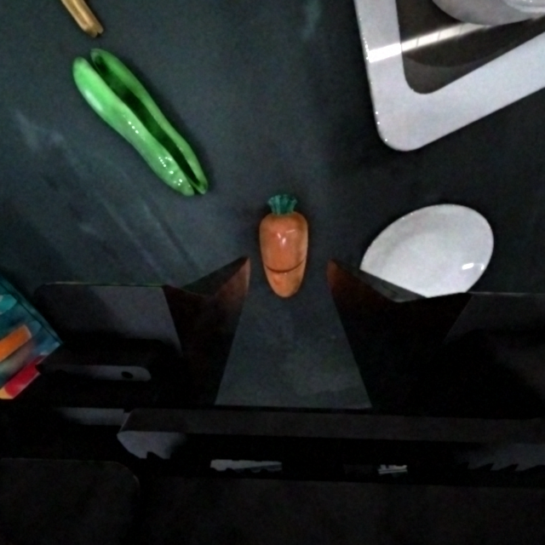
Tell me the distance from the viewpoint to the orange toy vegetable seen at [276, 233]. Don't use digits.
Twelve centimetres.
At what distance from the camera does the light brown sticks seen at [83, 16] appear? Don't use digits.
Ten centimetres.
If I'm looking through this camera, how far away is the green toy vegetable seen at [109, 108]? Don't use digits.
Eleven centimetres.
